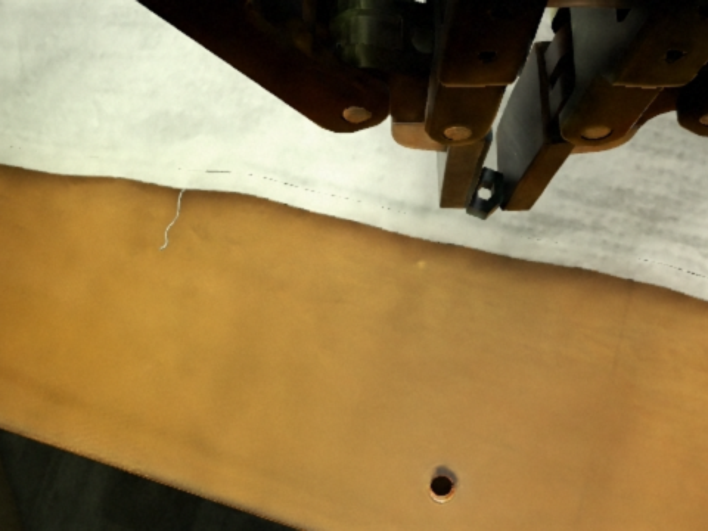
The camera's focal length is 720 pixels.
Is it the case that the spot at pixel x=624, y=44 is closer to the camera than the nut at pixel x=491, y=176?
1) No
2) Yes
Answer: 2
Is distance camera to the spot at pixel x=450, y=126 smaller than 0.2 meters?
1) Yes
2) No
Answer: 1
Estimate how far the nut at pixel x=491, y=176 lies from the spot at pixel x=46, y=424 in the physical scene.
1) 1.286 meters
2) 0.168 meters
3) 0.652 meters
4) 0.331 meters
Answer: 2
